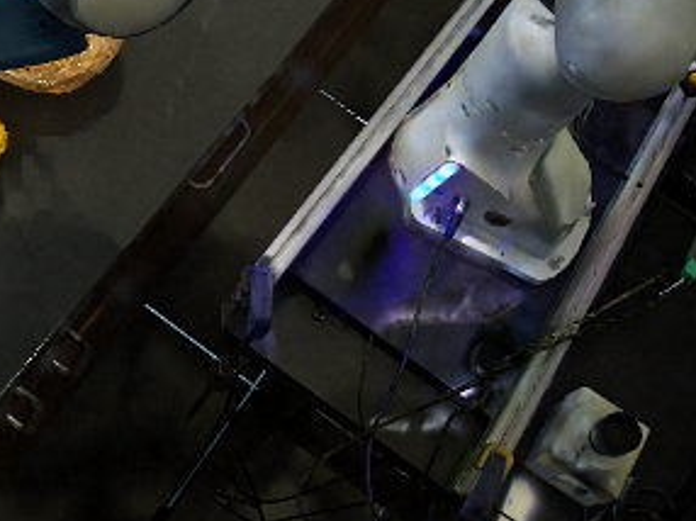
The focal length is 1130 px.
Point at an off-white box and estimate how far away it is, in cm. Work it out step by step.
Location: (607, 449)
Edges: (561, 489), (616, 406)
Apparent span = √((616 − 561)² + (489 − 406)²) = 100 px
True span ≈ 9.3 cm
Distance = focal length × true span / apparent span = 1130 × 9.3 / 100 = 105.1 cm
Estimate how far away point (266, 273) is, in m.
1.040
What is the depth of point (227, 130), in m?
1.057
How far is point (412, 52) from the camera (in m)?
2.333
